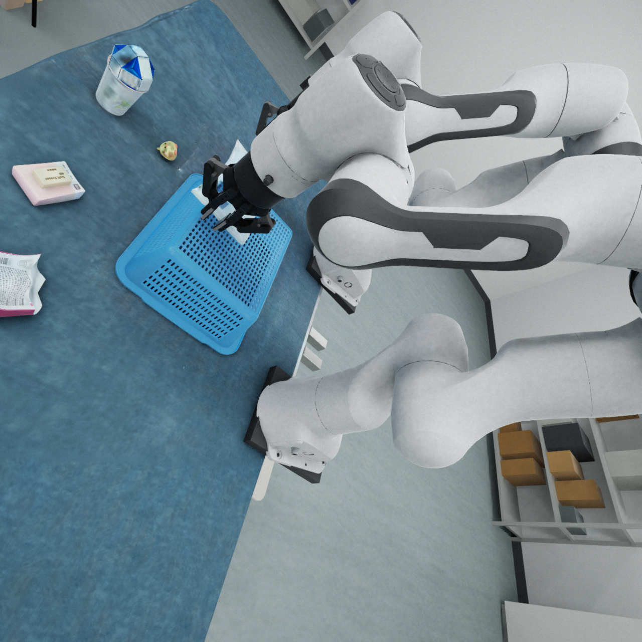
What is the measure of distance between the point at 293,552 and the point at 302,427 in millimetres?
1236

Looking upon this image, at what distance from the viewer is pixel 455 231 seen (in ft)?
1.170

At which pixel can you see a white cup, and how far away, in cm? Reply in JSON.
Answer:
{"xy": [113, 103], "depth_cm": 67.5}

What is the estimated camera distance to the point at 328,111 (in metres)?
0.378

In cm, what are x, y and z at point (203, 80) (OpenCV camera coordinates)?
(-29.7, -60.8, 93.3)

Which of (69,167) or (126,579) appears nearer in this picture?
(126,579)

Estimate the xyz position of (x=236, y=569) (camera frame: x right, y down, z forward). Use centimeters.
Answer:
(-31.5, 93.1, 138.3)

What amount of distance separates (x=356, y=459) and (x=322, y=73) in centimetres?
193.4

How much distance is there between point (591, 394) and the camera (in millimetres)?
437

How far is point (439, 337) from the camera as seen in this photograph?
56.4cm

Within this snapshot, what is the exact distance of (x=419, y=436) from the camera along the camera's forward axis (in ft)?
1.555

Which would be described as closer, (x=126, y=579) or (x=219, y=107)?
(x=126, y=579)

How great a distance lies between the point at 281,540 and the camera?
156.9 cm

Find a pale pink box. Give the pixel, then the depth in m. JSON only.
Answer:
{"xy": [33, 195], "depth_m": 0.533}

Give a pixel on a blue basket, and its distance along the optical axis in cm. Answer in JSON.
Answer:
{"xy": [161, 245], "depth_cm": 60.0}

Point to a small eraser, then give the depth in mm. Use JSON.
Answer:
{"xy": [45, 178], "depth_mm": 537}

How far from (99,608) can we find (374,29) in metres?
0.893

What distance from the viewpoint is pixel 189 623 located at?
534mm

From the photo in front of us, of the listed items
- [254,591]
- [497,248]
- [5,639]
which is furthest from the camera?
[254,591]

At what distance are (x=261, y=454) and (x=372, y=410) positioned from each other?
25.8 centimetres

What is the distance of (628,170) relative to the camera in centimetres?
34.6
